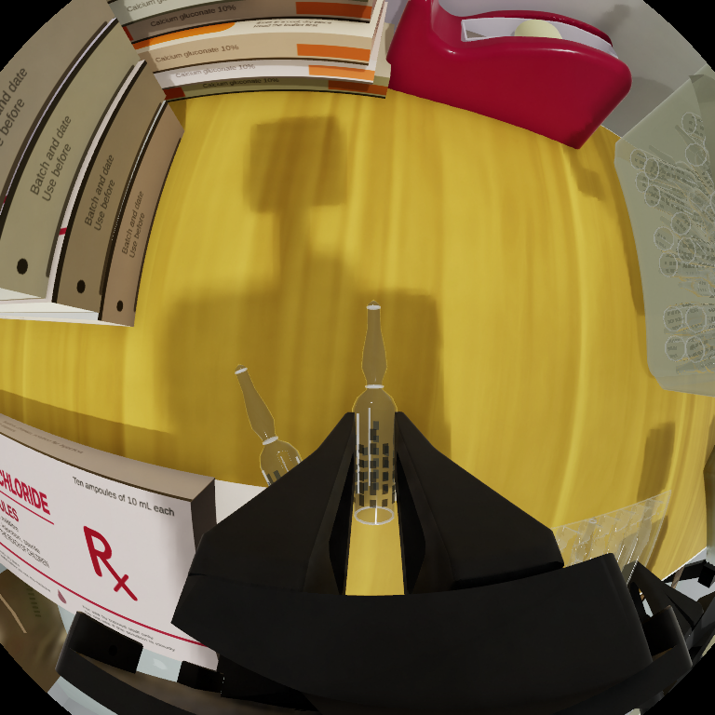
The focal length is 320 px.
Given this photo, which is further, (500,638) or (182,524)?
(182,524)

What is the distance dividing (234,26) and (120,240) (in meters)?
0.11

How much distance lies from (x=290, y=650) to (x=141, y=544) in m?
0.11

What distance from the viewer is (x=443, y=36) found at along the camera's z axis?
0.09 meters

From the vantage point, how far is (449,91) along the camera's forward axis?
12.2cm

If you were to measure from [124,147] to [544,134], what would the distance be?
220 mm

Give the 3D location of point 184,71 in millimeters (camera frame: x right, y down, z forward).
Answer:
(-86, -142, 93)

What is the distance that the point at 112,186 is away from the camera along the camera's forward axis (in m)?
0.08

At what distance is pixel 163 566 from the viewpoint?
0.09 meters

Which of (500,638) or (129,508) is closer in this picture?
(500,638)

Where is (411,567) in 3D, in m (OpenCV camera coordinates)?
(0.016, 0.063, 0.079)

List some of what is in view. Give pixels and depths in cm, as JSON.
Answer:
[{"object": "red tape dispenser", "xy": [532, 49], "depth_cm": 8.1}, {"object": "glass vial", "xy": [378, 485], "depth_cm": 10.6}]

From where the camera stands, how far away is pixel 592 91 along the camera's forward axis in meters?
0.09

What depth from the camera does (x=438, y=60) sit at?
104mm

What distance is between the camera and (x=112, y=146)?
0.07 m

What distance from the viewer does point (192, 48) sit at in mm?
77

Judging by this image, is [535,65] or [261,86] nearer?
[535,65]

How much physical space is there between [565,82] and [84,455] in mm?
300
